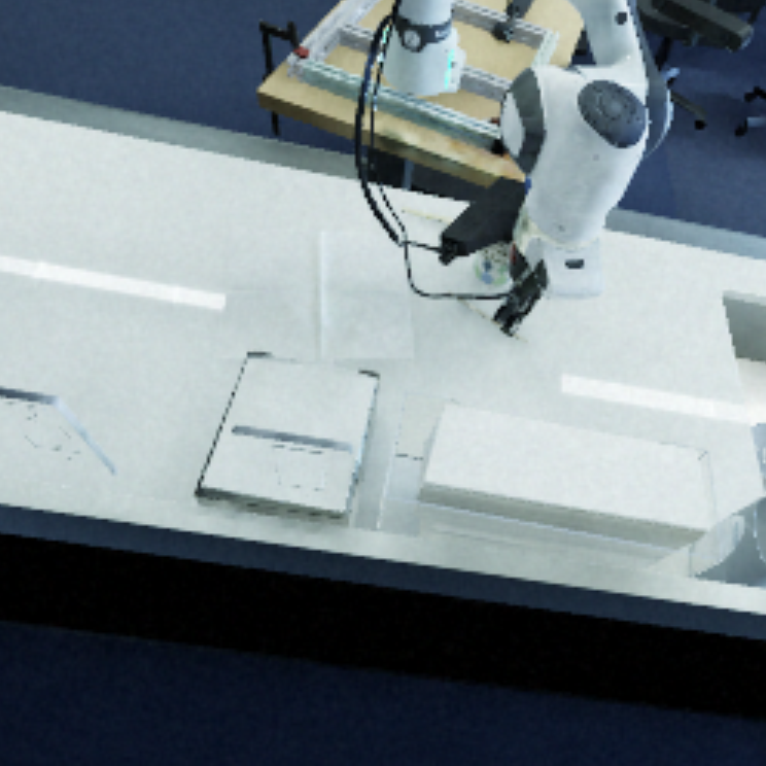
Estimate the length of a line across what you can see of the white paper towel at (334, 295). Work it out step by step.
True span ≈ 24.8 cm
Edge pixels: (225, 291), (410, 298)
Span in pixels = √((410 − 225)² + (298 − 291)²) = 185 px
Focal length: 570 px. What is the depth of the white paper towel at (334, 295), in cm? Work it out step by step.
Distance from the camera = focal length × true span ÷ span in pixels = 570 × 24.8 ÷ 185 = 76.4 cm
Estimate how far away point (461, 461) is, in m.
0.487
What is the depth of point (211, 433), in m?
0.657
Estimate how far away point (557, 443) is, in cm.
51.6
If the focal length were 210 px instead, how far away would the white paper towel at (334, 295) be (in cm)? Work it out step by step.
Distance from the camera = focal length × true span ÷ span in pixels = 210 × 24.8 ÷ 185 = 28.2 cm
